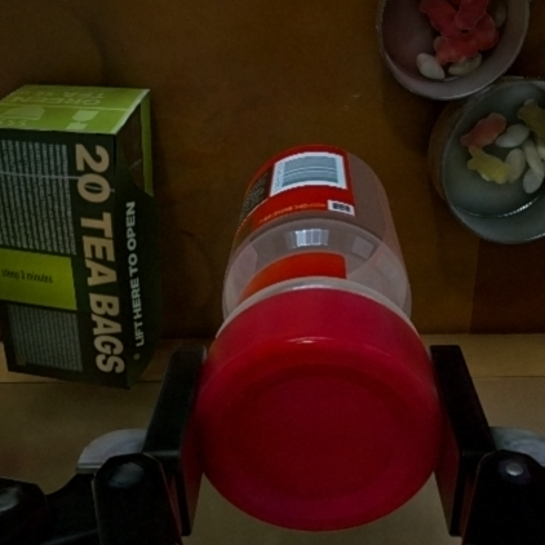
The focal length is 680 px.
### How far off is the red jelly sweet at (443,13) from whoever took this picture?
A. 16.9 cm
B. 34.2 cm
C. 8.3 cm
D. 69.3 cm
B. 34.2 cm

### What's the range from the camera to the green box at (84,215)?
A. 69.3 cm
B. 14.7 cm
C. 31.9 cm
C. 31.9 cm

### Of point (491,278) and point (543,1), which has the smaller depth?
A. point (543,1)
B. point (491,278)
A. point (543,1)

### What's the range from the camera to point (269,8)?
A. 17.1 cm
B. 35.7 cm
B. 35.7 cm

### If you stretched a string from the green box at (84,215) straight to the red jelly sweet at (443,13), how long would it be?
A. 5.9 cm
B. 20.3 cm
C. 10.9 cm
B. 20.3 cm

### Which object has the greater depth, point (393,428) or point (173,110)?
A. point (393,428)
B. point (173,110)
B. point (173,110)

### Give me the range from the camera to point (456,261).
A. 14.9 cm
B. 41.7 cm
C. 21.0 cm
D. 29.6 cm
B. 41.7 cm

